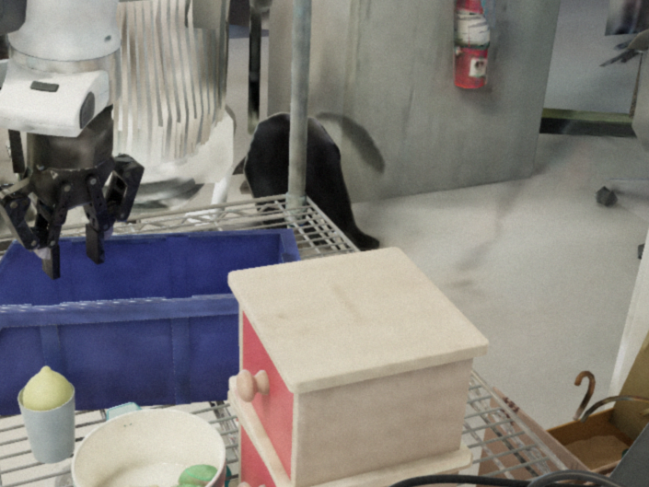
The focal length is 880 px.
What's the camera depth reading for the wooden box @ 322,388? 574 millimeters
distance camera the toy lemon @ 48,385 778 millimeters
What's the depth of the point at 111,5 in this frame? 693 millimeters
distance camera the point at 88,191 797 millimeters
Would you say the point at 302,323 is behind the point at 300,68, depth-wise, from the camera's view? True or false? false
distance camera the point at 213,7 1708 millimeters
